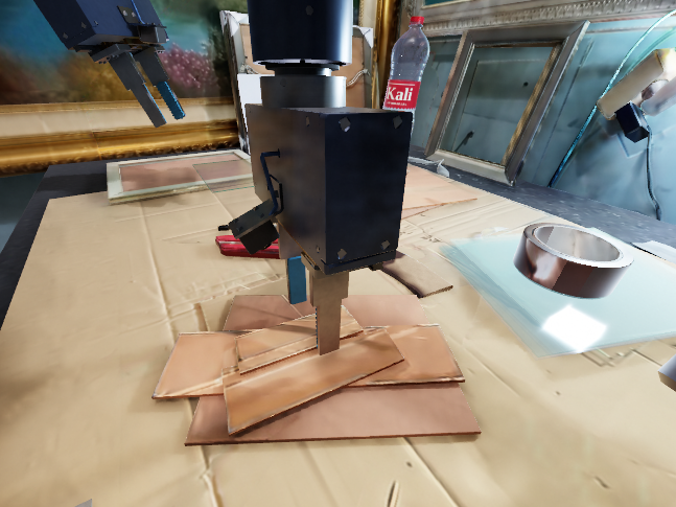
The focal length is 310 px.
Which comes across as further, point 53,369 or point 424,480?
point 53,369

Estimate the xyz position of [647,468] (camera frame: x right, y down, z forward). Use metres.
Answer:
(0.202, 0.141, 0.206)

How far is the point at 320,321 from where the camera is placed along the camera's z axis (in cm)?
22.0

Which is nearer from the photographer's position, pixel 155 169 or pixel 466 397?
pixel 466 397

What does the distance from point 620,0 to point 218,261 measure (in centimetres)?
78.0

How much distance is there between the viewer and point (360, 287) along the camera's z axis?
351 millimetres

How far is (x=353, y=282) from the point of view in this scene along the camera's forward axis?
359mm

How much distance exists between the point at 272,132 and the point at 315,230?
7.8cm

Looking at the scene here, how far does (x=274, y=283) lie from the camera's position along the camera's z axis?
13.76 inches

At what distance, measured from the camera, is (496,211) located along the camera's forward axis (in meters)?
0.556

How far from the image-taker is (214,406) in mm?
220

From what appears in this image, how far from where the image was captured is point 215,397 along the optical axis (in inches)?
8.86

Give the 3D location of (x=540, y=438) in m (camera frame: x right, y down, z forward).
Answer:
(0.141, 0.129, 0.218)

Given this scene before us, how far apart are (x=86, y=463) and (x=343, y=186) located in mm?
232

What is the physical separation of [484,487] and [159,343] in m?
0.269

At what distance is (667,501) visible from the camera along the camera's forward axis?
0.191m

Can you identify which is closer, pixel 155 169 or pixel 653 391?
pixel 653 391
